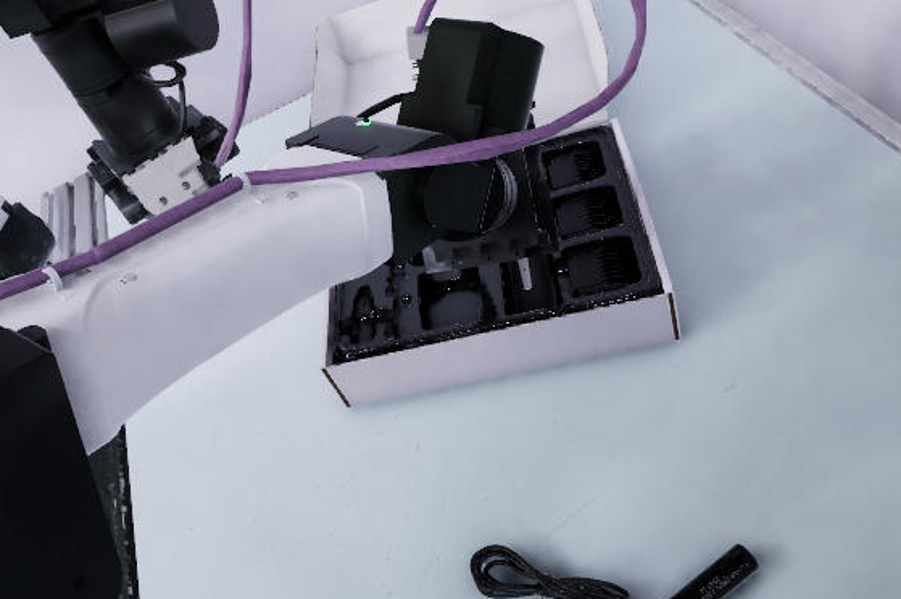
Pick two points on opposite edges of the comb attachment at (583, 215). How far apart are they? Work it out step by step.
Actual size ≈ 4.9 cm
Opposite edges: (557, 222), (613, 208)
Size in the image = √((613 - 557)² + (222 - 208)²) = 58 px
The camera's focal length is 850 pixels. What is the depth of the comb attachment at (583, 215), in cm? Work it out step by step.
Depth = focal length · actual size / size in the image = 850 · 4.9 / 58 = 71.8 cm
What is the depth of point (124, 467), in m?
0.756
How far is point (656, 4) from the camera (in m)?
0.955
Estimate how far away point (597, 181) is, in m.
0.722
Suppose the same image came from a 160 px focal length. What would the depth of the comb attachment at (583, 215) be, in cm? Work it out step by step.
Depth = focal length · actual size / size in the image = 160 · 4.9 / 58 = 13.5 cm
